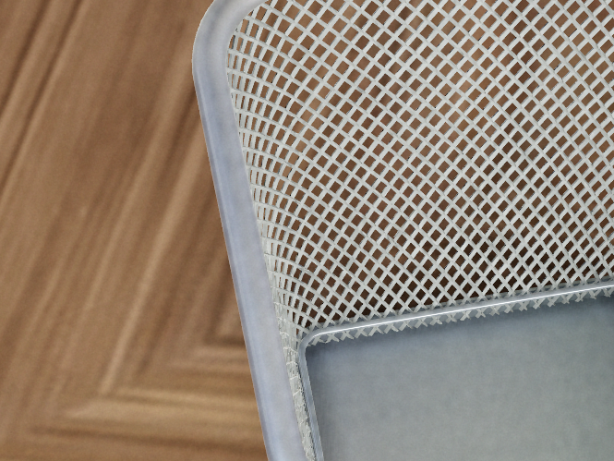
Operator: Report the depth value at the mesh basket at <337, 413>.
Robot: 478 millimeters
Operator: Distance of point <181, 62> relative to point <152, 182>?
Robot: 28 millimeters
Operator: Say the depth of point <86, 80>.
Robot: 511 millimeters
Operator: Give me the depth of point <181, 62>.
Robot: 513 millimeters
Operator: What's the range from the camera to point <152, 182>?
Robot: 501 millimeters
